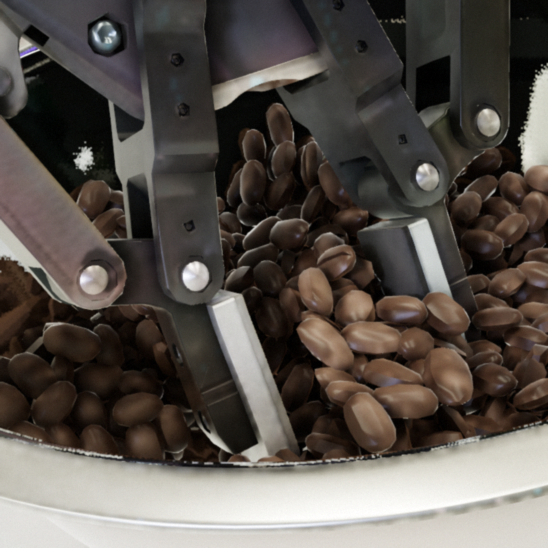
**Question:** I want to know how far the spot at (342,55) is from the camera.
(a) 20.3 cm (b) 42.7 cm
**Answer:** (a) 20.3 cm

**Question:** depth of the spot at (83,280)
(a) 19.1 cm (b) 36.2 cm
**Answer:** (a) 19.1 cm

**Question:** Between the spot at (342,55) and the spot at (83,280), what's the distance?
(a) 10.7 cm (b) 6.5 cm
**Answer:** (b) 6.5 cm

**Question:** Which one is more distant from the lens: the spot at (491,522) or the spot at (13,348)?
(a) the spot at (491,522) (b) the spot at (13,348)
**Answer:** (b) the spot at (13,348)

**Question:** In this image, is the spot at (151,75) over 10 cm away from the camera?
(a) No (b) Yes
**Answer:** (b) Yes

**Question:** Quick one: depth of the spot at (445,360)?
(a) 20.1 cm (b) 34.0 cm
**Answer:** (a) 20.1 cm

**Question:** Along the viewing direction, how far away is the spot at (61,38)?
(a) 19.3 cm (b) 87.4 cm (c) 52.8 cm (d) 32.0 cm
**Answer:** (a) 19.3 cm

